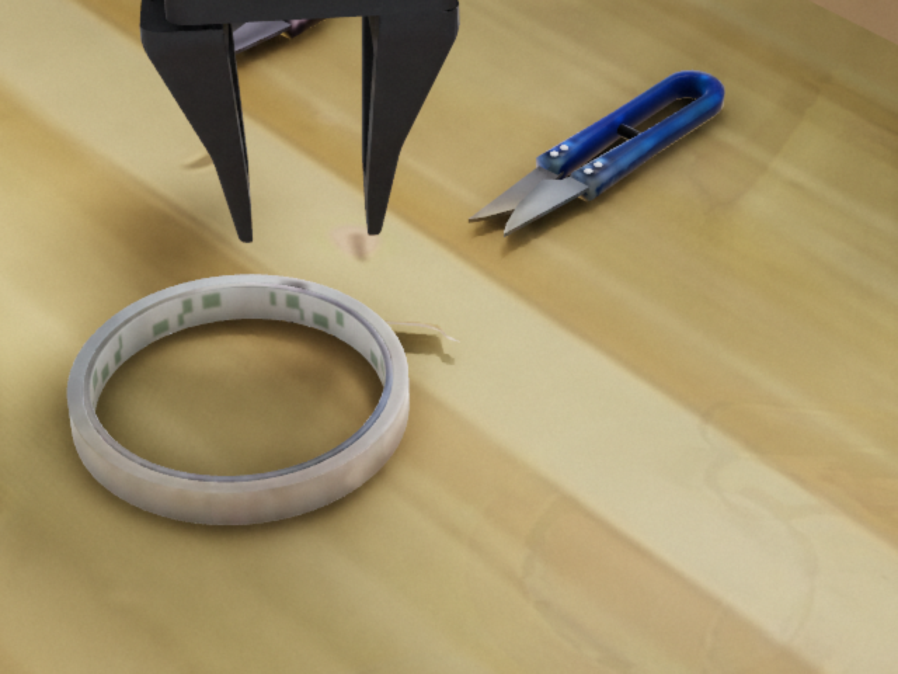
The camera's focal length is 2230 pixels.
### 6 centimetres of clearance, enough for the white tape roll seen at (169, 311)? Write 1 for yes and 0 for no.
0

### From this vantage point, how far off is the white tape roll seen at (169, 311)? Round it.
62 centimetres

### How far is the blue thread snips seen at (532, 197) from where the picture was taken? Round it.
67 centimetres

